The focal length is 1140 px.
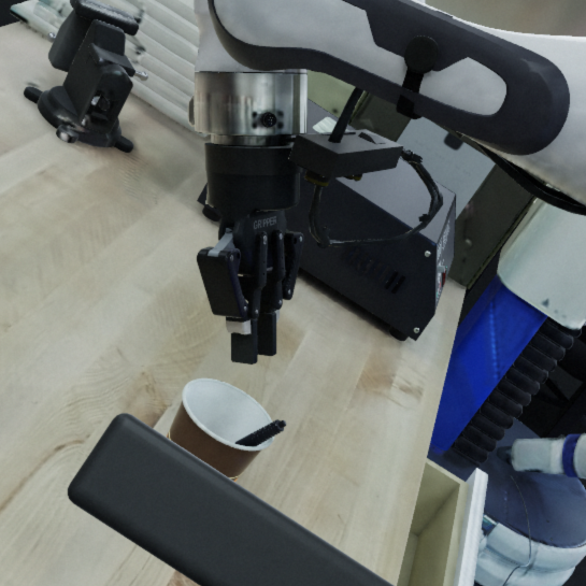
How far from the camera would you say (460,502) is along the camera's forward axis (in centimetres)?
139.5

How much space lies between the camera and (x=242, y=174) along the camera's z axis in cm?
87.8

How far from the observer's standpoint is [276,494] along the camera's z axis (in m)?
1.098

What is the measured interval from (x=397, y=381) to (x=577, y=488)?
4.580ft

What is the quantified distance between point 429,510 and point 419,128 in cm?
61.0

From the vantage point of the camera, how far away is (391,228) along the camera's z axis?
1481 millimetres

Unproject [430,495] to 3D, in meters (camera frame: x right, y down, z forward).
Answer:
(0.177, 0.260, 1.448)

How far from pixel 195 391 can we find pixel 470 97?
0.404m

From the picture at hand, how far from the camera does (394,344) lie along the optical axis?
5.000ft

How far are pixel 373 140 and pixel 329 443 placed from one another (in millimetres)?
433

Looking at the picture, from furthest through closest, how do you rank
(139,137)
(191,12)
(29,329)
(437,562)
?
(191,12) → (139,137) → (437,562) → (29,329)

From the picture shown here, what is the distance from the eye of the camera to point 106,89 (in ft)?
4.931

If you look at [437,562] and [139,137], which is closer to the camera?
[437,562]

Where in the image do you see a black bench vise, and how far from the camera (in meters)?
(95, 81), 1.506 meters

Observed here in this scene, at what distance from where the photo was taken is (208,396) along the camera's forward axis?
1.001 m

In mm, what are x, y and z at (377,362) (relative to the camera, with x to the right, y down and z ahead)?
(109, 90, 1453)

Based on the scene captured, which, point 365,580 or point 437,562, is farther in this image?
point 437,562

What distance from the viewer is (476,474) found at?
1449 millimetres
